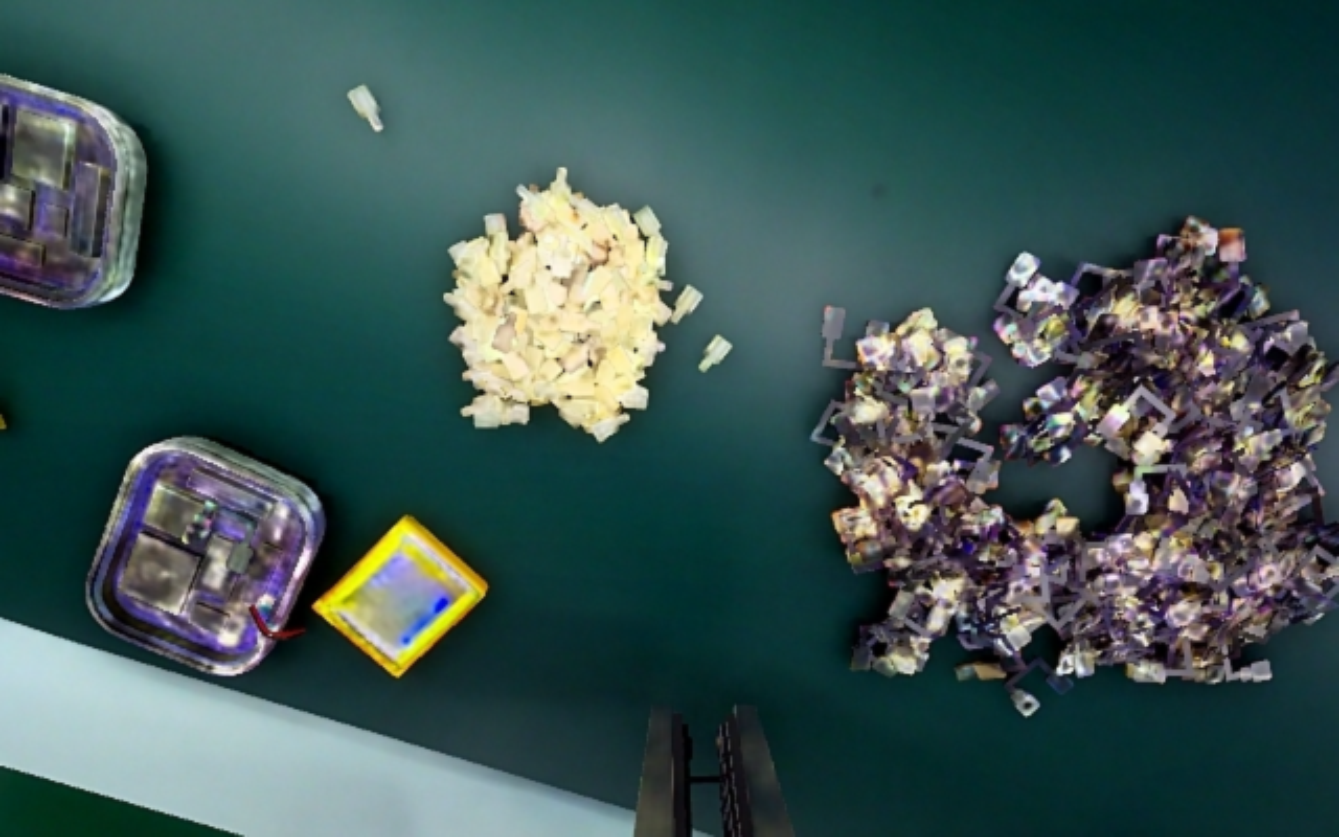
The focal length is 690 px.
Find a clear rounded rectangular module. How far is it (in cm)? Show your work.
Position in the image: (206, 612)
Edges: (109, 520), (299, 589)
Size in the image = √((299 − 109)² + (589 − 520)²) = 202 px
Actual size ≈ 4.2 cm
Distance from the camera = focal length × actual size ÷ size in the image = 690 × 4.2 ÷ 202 = 14.3 cm
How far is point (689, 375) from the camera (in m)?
0.156
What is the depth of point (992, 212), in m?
0.150
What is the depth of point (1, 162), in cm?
13.5
